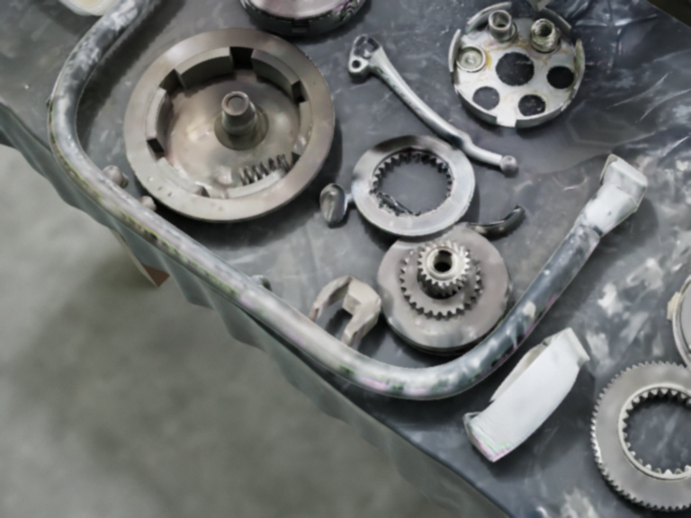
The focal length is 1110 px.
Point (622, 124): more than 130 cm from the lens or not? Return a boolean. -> False
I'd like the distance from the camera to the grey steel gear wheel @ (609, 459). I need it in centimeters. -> 78.3 cm
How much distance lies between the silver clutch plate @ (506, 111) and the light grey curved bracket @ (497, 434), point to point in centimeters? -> 26.8 cm
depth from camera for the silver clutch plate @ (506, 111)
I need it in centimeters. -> 89.2 cm
